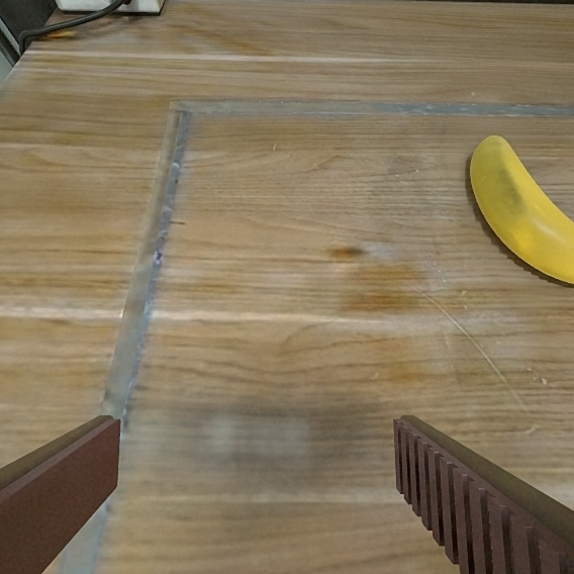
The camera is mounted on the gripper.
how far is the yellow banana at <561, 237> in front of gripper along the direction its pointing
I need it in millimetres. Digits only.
81
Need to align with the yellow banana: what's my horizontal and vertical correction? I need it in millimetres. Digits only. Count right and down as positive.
210, -94
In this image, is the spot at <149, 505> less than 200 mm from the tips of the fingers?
Yes.
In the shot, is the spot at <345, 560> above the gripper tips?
No.
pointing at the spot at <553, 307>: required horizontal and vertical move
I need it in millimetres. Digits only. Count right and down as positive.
221, -46
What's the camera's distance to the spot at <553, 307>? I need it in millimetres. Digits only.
193
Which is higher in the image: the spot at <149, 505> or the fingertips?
The fingertips.
